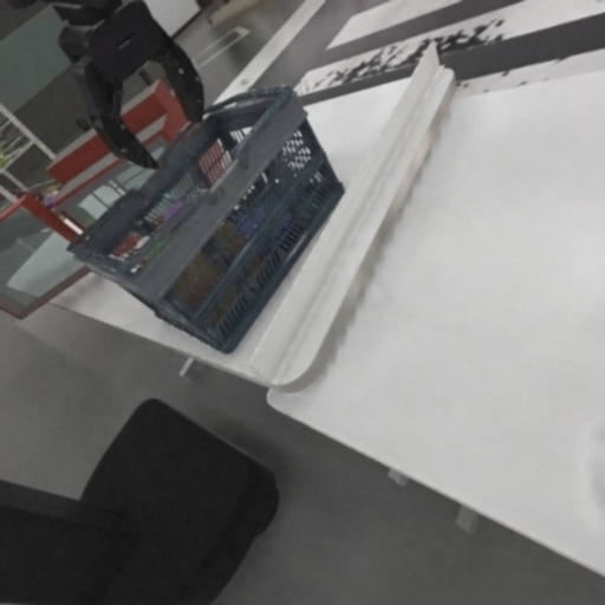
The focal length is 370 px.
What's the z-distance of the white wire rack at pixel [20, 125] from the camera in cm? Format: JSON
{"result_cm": 149.9}

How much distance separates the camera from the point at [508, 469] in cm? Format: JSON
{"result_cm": 29.2}

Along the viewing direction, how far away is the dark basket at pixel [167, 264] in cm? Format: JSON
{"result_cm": 36.8}

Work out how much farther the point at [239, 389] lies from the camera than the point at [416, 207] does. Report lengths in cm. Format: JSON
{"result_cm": 93.0}

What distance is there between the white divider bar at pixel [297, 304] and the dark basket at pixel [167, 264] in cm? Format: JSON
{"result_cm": 14.5}

